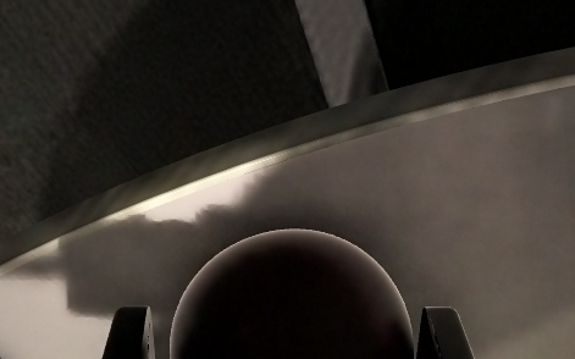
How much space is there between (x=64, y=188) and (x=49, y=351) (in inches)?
34.05

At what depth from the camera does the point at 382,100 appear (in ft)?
0.566

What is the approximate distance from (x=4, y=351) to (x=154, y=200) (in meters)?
0.064

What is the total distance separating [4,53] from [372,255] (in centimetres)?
85.6

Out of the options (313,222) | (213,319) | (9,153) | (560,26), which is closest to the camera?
(213,319)

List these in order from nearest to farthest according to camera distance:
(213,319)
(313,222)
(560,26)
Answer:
1. (213,319)
2. (313,222)
3. (560,26)

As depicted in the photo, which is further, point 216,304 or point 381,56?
point 381,56

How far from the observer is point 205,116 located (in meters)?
0.971

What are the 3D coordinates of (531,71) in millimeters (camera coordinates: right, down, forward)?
(55, -24, 166)

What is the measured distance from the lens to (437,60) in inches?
36.83

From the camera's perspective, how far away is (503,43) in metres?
0.925

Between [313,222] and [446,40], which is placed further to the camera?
[446,40]

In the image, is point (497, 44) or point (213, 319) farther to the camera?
point (497, 44)

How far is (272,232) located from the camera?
0.538 feet

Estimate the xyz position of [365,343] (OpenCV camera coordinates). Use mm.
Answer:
(15, 32, 146)

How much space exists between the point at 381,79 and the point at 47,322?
777 millimetres

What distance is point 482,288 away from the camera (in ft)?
0.618

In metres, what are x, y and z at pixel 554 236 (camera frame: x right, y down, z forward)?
(0.065, 0.014, 0.181)

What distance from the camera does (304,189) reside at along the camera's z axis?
0.173m

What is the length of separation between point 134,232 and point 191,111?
2.628ft

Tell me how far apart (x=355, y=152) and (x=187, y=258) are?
0.164 ft

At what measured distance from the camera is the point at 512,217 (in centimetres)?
17.8

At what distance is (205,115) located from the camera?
0.970 meters
